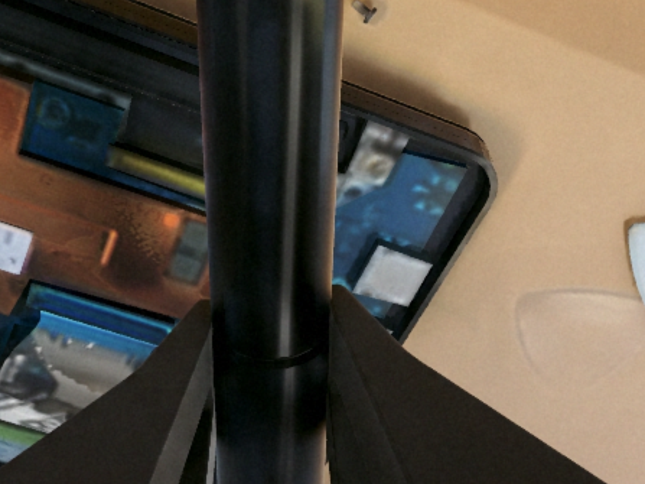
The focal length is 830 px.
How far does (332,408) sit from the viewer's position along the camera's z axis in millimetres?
127

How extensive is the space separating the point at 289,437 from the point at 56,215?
81 mm

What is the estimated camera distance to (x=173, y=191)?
180mm

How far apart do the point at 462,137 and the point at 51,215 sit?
0.299 feet

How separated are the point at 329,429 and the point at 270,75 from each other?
0.191 ft

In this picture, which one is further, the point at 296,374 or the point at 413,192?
the point at 413,192

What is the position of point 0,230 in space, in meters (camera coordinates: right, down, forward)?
(-0.071, -0.002, 0.179)

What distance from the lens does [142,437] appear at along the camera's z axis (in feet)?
0.279

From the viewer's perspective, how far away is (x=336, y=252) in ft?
0.625

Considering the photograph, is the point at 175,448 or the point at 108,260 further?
the point at 108,260

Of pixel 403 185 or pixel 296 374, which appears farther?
pixel 403 185

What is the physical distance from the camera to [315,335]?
12.1 cm

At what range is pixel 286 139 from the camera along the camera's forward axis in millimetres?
101

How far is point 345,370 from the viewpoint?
0.355 feet

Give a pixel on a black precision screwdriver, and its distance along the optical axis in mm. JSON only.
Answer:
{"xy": [274, 197], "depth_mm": 105}

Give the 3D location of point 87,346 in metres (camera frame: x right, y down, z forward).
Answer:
(-0.057, 0.025, 0.199)

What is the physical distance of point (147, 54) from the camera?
16.2cm

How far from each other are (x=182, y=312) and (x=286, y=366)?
0.079 metres
